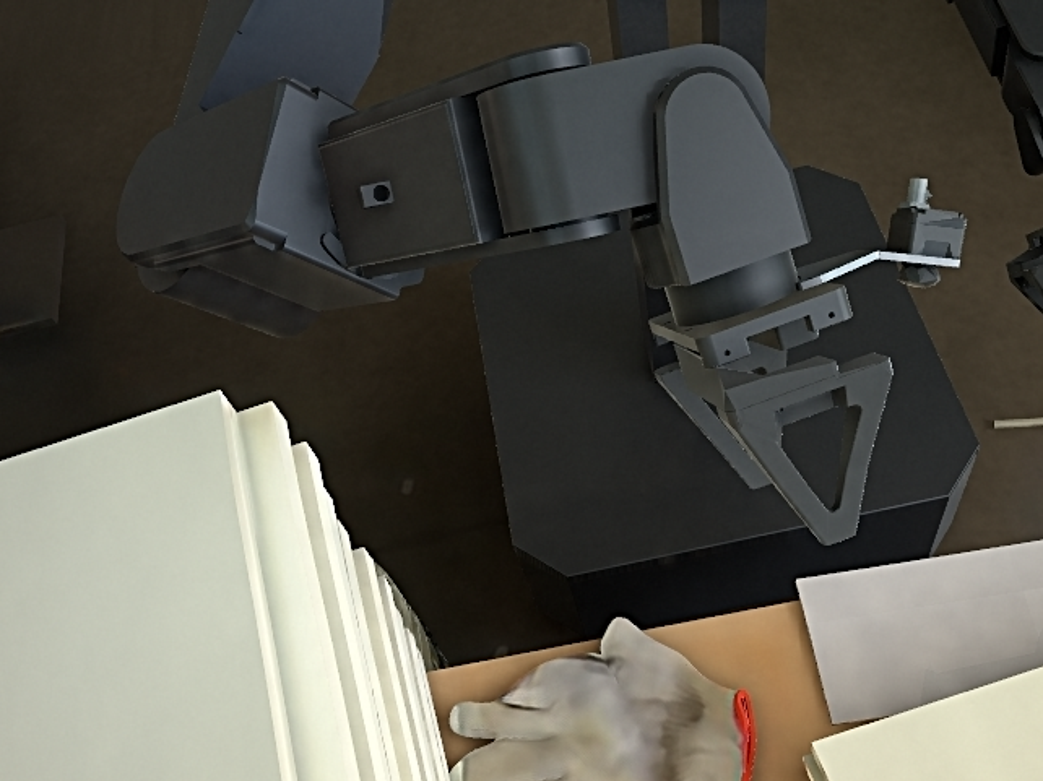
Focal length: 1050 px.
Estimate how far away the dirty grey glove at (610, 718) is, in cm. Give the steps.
Real size ~ 16.2 cm
Edge pixels: (482, 737), (748, 698)
Apparent size = sqrt((748 - 482)**2 + (737 - 698)**2) = 269 px
Depth = focal length * real size / apparent size = 1050 * 16.2 / 269 = 63.2 cm
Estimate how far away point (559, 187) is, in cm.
42.5
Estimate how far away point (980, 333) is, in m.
1.693
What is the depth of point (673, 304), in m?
0.464
